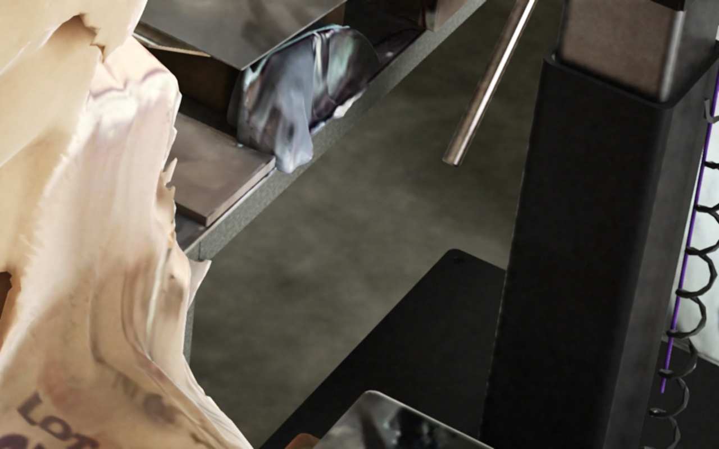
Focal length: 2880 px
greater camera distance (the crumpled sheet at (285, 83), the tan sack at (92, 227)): The crumpled sheet
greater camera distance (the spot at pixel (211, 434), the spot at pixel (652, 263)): The spot at pixel (652, 263)
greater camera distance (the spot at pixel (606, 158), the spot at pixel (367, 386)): The spot at pixel (367, 386)
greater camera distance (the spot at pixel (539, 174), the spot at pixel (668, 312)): The spot at pixel (668, 312)
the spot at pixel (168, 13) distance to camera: 2.90 m
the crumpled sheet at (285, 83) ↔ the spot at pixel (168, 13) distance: 0.14 m
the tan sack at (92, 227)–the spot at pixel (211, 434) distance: 0.21 m
